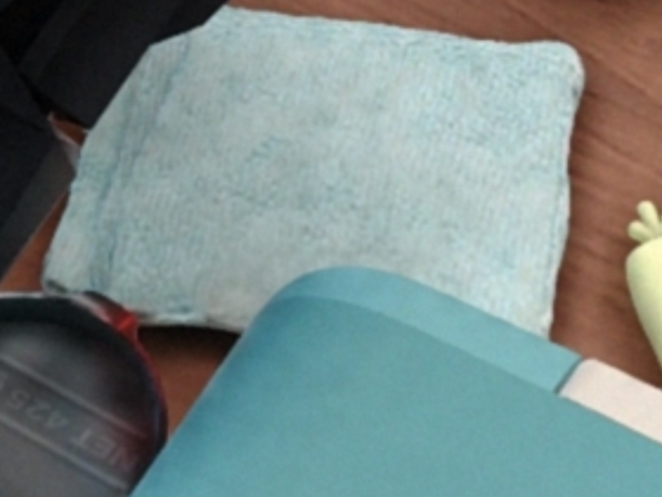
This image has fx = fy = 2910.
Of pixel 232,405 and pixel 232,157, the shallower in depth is pixel 232,405.
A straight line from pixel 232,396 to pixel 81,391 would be 9.2 cm long.
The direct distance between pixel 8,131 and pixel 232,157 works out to 18.3 cm.
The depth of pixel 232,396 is 52.0 cm.
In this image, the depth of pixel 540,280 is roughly 69.3 cm.
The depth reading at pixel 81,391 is 60.5 cm.
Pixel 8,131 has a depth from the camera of 53.7 cm.
